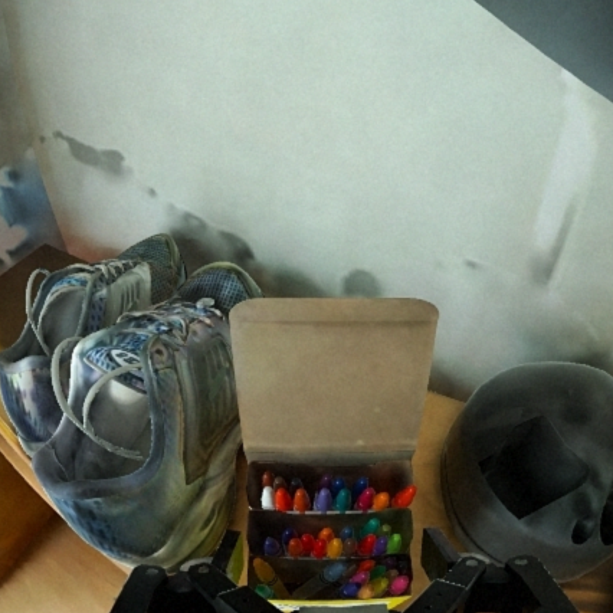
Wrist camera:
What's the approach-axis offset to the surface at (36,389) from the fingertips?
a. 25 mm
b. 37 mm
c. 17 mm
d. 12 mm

b

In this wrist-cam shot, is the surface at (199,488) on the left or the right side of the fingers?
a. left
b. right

a

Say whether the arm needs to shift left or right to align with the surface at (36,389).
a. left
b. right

a

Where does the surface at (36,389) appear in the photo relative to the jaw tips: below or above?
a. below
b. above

b

